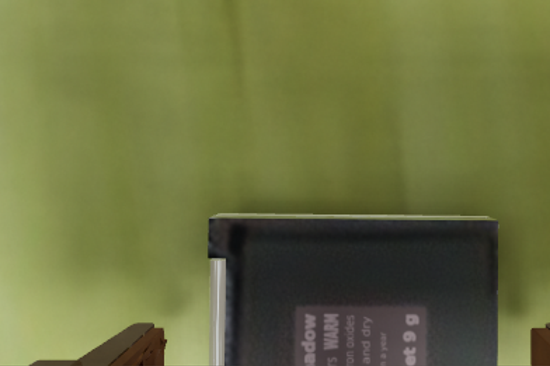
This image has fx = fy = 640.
To aim at point column 407, row 314, where should the TCP go, across and up or down? Tell me briefly. Answer: About 0.013 meters to the right and 0.005 meters up.
Tell the distance of the fingers tips to point column 235, row 257. Tell me briefly. Answer: My estimate: 0.034 meters.
How far is point column 373, row 223 laterally from where the fingertips are? Tell me briefly. Answer: Something like 0.005 meters to the right.
